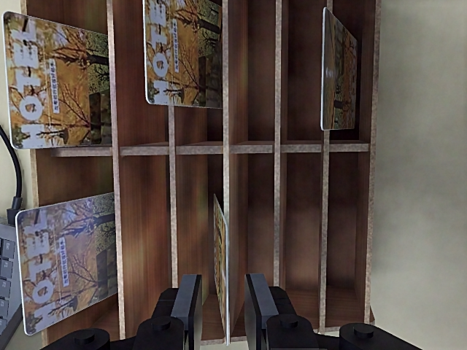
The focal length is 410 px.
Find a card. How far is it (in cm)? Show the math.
Pixel: (85, 269)
Edge pixels: (64, 202), (73, 314)
Size in the image = √((73 − 64)² + (314 − 202)²) = 112 px
Actual size ≈ 5.4 cm
Depth = focal length × actual size ÷ size in the image = 410 × 5.4 ÷ 112 = 19.8 cm
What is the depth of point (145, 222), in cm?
22.0
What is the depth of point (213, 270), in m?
0.261
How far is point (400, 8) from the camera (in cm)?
27.6
